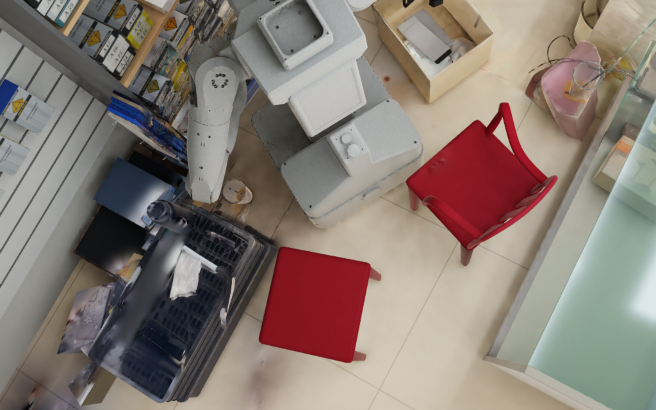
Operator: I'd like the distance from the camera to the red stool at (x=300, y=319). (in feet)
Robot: The depth is 6.9 ft.
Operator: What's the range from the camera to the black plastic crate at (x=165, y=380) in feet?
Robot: 6.9 ft or so.
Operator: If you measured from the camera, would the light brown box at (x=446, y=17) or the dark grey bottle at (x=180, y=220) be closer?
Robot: The dark grey bottle, it seems.
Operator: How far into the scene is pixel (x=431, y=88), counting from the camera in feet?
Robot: 7.8 ft, roughly.
